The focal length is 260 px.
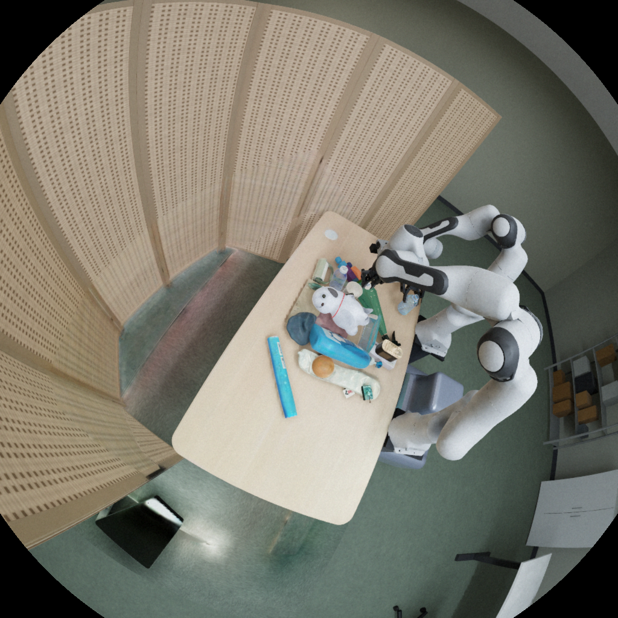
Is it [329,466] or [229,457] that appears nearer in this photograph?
[229,457]

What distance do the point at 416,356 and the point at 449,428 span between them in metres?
0.670

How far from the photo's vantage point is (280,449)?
762 millimetres

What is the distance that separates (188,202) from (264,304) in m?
0.808

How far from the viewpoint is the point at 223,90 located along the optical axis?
31.16 inches

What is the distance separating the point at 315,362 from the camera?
2.970 feet

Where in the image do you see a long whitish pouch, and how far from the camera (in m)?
[344, 378], 0.925 m

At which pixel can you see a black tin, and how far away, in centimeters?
(392, 351), 95.5 centimeters

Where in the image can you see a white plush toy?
[331,303]

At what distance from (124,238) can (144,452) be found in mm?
977

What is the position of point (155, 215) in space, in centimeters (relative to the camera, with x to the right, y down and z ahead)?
(-80.7, -49.3, 111.2)

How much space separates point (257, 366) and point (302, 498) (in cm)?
49.9

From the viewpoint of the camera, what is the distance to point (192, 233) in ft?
4.852

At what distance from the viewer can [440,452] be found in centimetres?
57.8

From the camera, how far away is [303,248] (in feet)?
3.877

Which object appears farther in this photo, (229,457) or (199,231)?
(199,231)

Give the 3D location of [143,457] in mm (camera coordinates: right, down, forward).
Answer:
(-596, 537, 677)

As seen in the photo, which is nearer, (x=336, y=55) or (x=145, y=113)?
(x=145, y=113)

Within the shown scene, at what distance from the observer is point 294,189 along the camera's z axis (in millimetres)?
1406

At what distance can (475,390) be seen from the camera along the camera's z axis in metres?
0.666

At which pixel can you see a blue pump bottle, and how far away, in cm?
[340, 348], 87.9 cm

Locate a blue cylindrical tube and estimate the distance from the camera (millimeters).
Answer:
[274, 351], 873 millimeters
